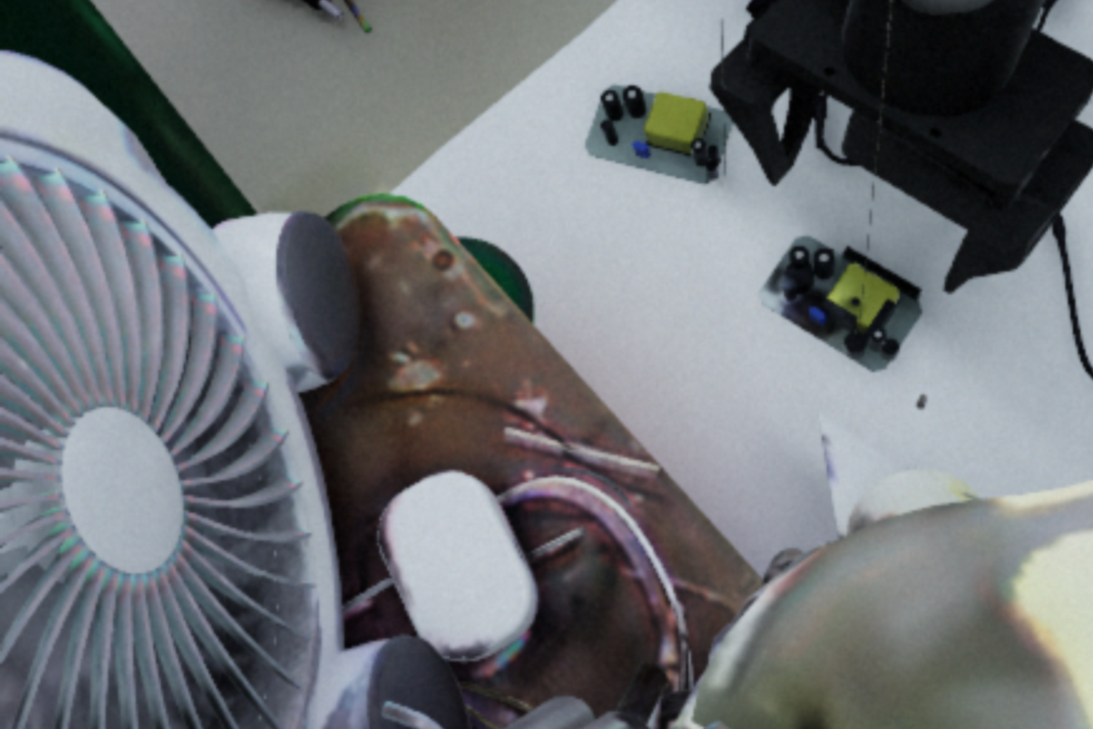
<question>Would you say the small white adapter box or the circuit board at 810,295 is farther from the camera?</question>
<answer>the circuit board</answer>
<question>Verify: width of the small white adapter box > 2 cm? Answer yes or no.</question>
<answer>yes</answer>
<question>Estimate the true distance between the circuit board at 810,295 and the small white adapter box at 471,602.</question>
<answer>20.7 cm</answer>
<question>Could you tell me how long the small white adapter box is in the real world?</question>
<answer>6.7 cm</answer>
